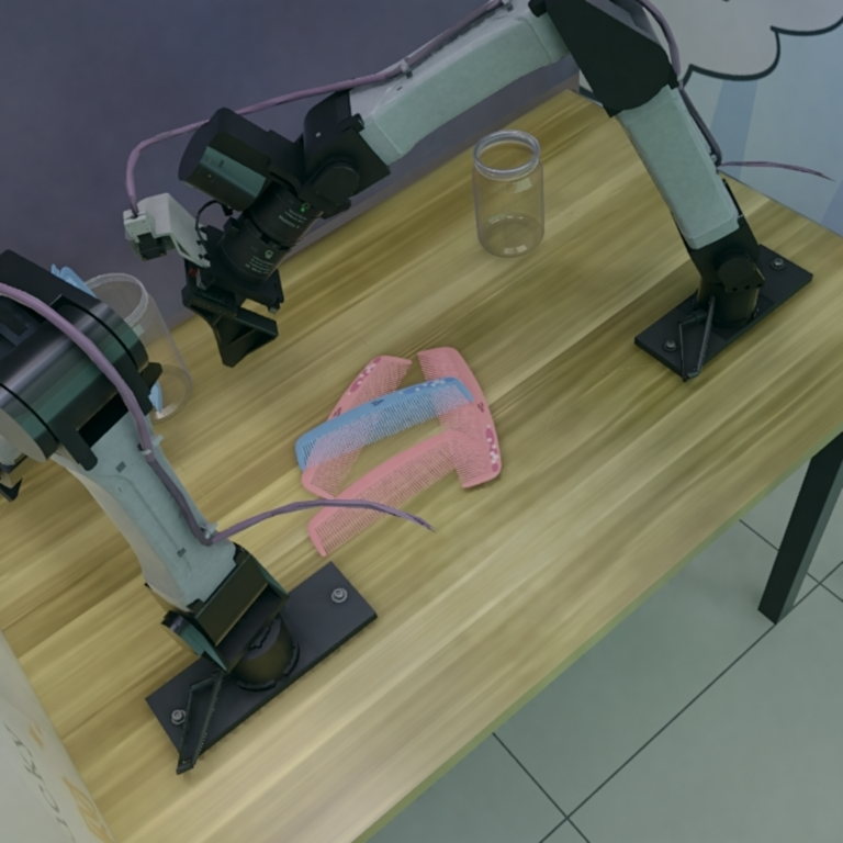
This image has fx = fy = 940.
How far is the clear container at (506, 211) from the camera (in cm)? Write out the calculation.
Actual size ≈ 14.8 cm
Edge pixels: (506, 130), (510, 257)
Apparent size = √((510 − 506)² + (257 − 130)²) = 127 px
Distance = focal length × actual size / apparent size = 940 × 14.8 / 127 = 109.5 cm
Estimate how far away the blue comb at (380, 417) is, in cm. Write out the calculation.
Actual size ≈ 19.4 cm
Edge pixels: (296, 452), (463, 384)
Apparent size = √((463 − 296)² + (452 − 384)²) = 180 px
Distance = focal length × actual size / apparent size = 940 × 19.4 / 180 = 101.3 cm
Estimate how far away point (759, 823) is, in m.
1.417
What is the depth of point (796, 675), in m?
1.546
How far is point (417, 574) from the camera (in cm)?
90.6
